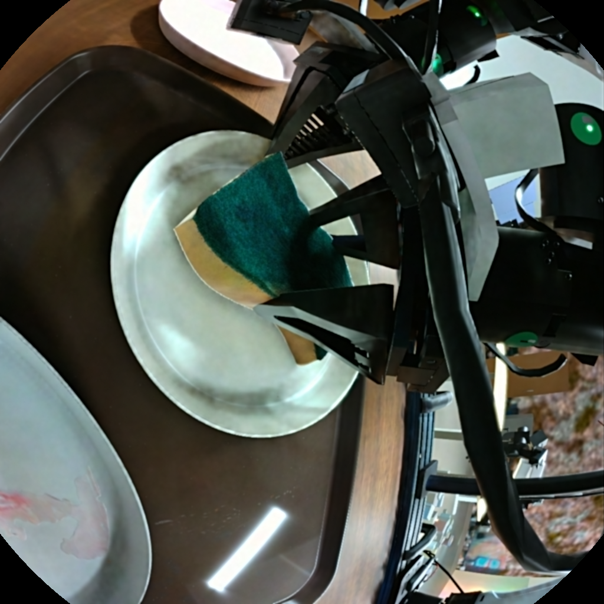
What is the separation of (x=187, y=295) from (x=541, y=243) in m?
0.17

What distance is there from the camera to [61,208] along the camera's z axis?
0.09 m

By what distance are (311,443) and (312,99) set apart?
22.3 cm

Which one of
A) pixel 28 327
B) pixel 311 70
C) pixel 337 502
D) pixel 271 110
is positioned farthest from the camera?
pixel 271 110

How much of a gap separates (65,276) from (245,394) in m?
0.11

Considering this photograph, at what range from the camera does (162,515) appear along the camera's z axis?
9.1 centimetres

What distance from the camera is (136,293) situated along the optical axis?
104mm

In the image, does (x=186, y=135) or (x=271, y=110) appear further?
(x=271, y=110)

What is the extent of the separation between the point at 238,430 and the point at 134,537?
3.21 inches

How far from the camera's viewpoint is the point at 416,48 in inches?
3.64

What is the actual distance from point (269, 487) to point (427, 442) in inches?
9.49

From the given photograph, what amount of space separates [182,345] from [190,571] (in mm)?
143

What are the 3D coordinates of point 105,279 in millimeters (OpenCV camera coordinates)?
(-93, -11, 100)

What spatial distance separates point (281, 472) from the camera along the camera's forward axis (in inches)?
5.80

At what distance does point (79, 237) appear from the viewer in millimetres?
92

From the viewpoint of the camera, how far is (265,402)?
14.5 centimetres

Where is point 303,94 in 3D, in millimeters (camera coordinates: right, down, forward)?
(1, -123, 122)

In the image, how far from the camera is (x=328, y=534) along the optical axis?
15.6 centimetres

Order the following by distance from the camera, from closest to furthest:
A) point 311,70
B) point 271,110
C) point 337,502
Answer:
1. point 311,70
2. point 337,502
3. point 271,110

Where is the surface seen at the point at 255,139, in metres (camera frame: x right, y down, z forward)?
(-0.031, -0.107, 0.148)

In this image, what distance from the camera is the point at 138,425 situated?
0.323ft

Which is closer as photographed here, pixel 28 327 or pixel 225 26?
pixel 28 327
